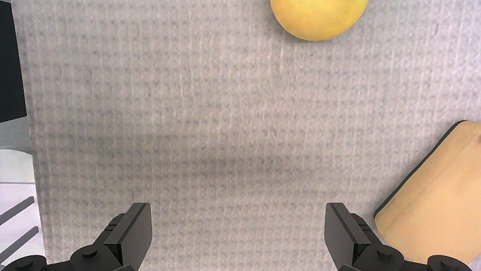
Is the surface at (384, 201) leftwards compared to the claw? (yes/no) No.
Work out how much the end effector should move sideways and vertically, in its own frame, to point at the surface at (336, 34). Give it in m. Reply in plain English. Go 0.062 m right and 0.092 m up.
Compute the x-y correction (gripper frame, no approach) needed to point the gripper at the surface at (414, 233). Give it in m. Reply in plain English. The gripper should go 0.135 m right and 0.054 m down.
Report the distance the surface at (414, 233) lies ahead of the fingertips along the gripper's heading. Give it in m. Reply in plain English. About 0.071 m.
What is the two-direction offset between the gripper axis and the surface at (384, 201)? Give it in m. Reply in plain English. You'd move 0.125 m right and 0.041 m down.
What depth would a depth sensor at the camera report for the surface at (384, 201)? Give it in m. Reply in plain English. 0.266 m or so.
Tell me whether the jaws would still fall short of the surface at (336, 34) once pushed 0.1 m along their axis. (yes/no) No.
